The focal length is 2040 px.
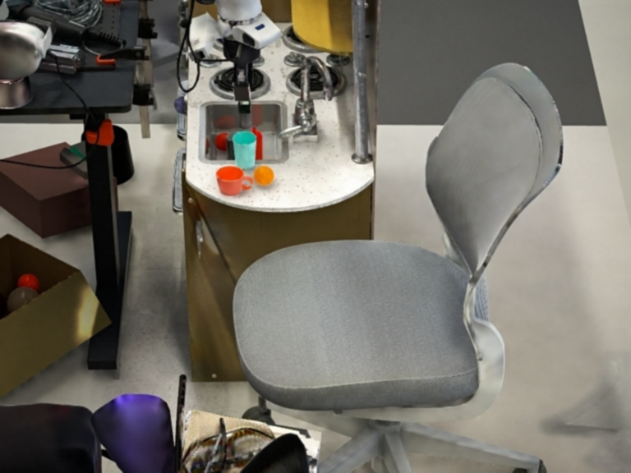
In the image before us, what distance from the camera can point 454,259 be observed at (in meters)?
4.094

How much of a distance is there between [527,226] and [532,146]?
4.350ft

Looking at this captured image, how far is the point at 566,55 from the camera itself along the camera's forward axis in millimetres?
5703

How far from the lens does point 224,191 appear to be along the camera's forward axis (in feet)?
13.384

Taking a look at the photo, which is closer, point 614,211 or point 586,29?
point 614,211

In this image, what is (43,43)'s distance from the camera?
4042 mm

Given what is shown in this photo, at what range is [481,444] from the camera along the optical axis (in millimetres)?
4121

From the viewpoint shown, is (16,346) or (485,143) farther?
(16,346)

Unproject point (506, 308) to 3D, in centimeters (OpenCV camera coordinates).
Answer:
(44.2, 16.6, 472.2)

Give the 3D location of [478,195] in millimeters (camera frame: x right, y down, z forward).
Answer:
(307, -78, 3834)

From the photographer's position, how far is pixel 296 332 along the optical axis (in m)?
3.865

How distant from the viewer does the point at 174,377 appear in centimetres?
450.3

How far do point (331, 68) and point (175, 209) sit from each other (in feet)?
1.614

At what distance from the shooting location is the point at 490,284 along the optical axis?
479.9 centimetres

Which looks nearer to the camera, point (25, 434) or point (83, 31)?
point (25, 434)

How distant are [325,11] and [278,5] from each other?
18.09 inches

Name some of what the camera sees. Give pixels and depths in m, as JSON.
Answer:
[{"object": "faucet", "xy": [324, 68], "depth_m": 4.140}, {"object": "tap lever", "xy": [287, 132], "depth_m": 4.226}, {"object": "coiled grey cable", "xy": [34, 4], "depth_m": 4.370}, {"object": "grey chair", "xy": [352, 316], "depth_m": 3.901}, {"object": "red-orange cup", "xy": [231, 181], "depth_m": 4.059}]

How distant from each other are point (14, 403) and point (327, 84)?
3.265 ft
